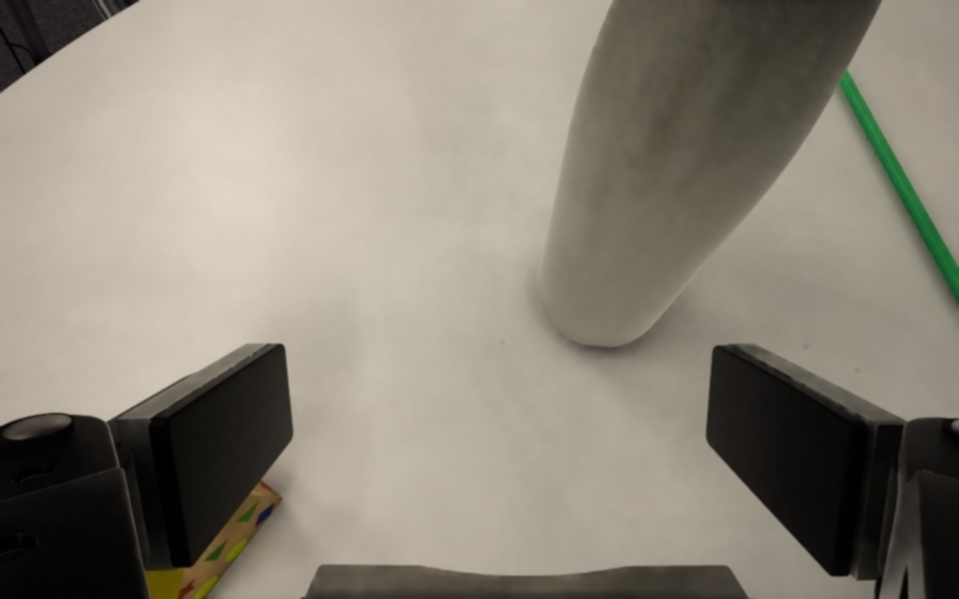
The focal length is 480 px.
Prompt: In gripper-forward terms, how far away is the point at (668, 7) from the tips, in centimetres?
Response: 1.3 centimetres

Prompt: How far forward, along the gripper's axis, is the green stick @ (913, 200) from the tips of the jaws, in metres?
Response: 0.198 metres

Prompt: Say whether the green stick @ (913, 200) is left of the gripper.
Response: No

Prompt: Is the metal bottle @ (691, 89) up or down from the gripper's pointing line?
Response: Up

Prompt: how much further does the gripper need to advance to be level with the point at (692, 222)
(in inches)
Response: 1.8 inches

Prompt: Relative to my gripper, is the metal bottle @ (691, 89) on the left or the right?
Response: Right

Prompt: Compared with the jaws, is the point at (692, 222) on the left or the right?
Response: Right

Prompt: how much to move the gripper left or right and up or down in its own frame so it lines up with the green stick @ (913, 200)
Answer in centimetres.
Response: Right: 26.5 centimetres, up: 4.0 centimetres

